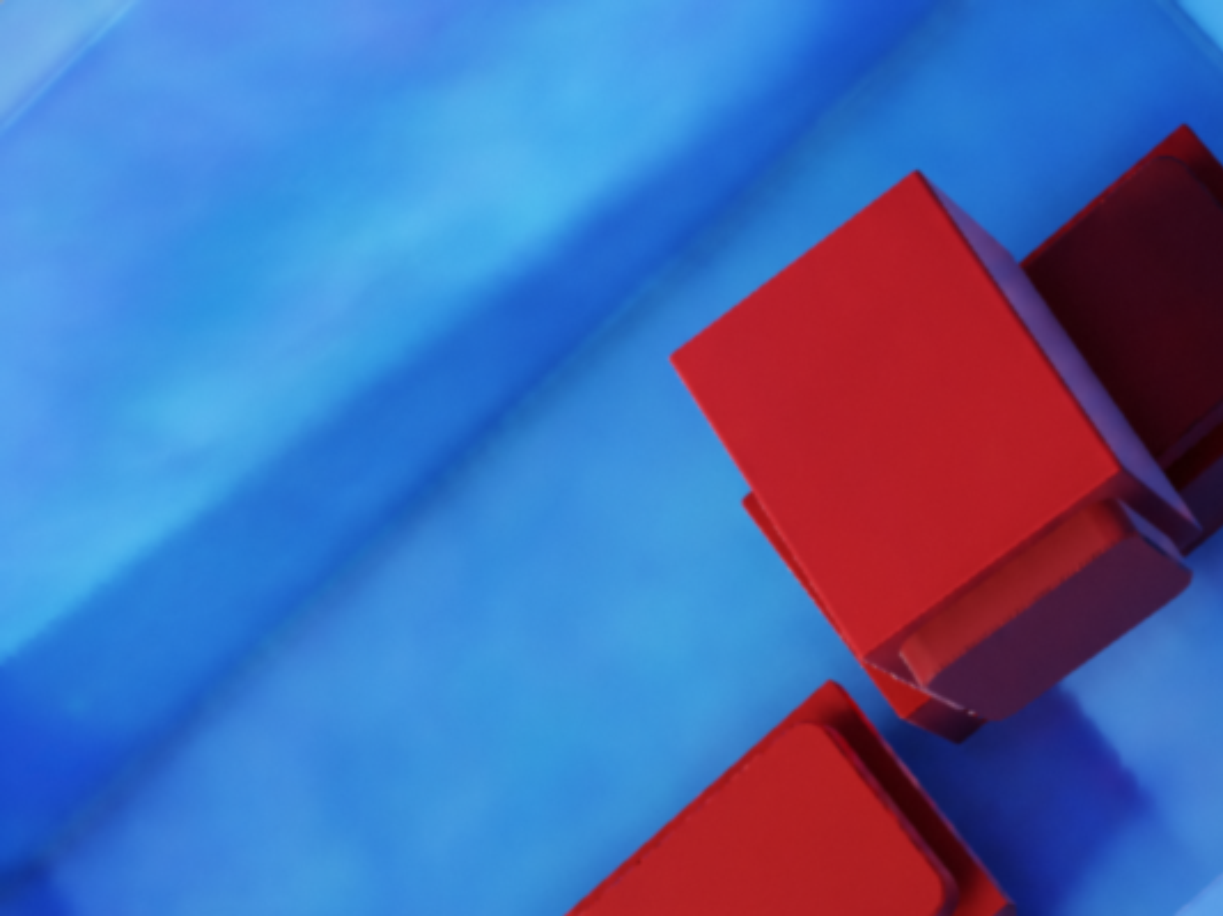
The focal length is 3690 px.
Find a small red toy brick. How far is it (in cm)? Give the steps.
Position in the image: (909, 531)
Opposite edges: (798, 258), (1080, 665)
Size in the image = sqrt((1080 - 798)^2 + (665 - 258)^2) = 495 px
Physical size ≈ 5.1 cm
Depth = focal length * physical size / size in the image = 3690 * 5.1 / 495 = 38.0 cm
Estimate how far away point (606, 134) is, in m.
0.409
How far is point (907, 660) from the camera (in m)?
0.363
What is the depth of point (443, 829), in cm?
43.4
